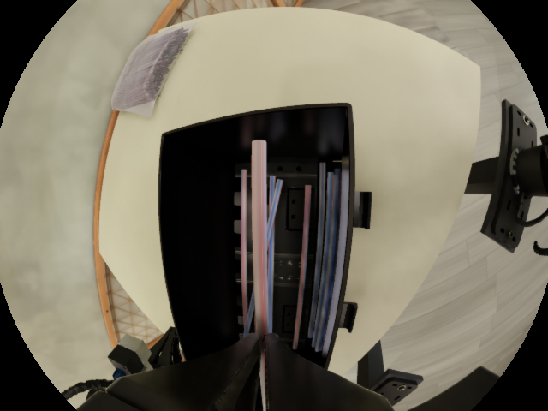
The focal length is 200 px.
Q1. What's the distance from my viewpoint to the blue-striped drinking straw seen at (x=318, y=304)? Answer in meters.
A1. 0.176 m.

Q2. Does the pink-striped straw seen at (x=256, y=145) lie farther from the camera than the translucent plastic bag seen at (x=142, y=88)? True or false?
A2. False.

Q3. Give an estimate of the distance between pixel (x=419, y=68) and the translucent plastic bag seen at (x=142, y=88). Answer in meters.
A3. 0.500 m.

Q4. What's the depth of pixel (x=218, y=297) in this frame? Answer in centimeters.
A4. 17.2 cm.

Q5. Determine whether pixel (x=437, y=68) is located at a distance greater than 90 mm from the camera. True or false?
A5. True.

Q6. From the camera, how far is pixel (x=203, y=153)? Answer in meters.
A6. 0.149 m.

